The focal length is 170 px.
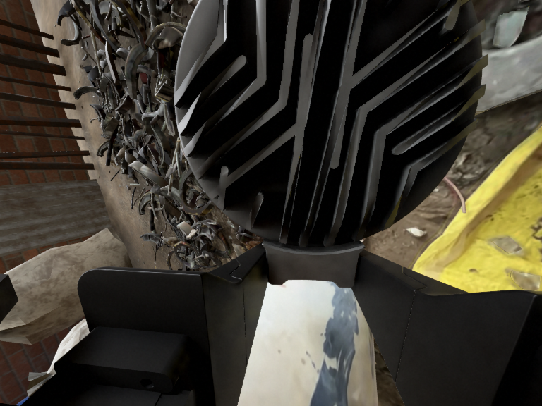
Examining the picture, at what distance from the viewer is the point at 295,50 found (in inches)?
2.55

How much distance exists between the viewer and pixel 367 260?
73mm

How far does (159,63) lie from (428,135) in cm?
55.5

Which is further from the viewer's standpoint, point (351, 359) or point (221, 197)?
point (351, 359)

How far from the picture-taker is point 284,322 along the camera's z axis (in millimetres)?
198

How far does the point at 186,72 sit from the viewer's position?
69 mm

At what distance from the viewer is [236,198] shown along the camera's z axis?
0.265ft

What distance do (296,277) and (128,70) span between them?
68.5cm

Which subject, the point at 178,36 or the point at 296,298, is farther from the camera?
the point at 178,36

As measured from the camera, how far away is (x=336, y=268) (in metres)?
0.080

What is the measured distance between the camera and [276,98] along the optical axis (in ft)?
0.227

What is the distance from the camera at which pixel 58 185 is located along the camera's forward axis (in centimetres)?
124.2

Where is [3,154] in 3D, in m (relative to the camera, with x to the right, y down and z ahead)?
(-1.615, -0.292, 1.021)

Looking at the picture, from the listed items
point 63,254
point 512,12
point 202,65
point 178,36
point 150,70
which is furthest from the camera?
point 63,254

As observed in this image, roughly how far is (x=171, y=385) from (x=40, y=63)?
1901 mm

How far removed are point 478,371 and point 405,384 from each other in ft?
0.096

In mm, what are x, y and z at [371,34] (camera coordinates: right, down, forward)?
(37, -62, 62)
